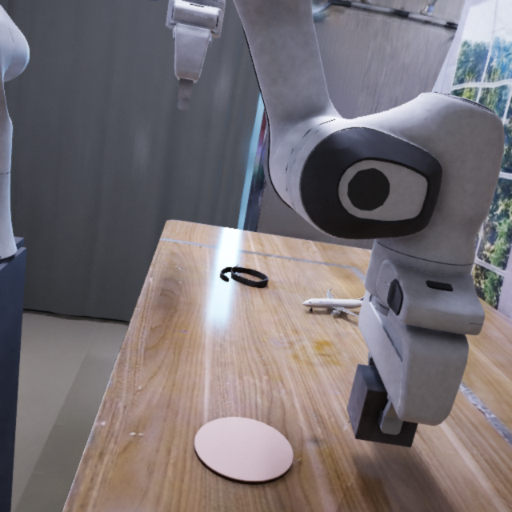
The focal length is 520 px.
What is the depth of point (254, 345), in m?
0.745
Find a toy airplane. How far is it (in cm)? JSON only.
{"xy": [337, 302], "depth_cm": 92.3}
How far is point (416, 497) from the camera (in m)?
0.491
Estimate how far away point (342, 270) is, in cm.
121.4
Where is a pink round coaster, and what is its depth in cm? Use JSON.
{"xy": [234, 456], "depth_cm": 49.5}
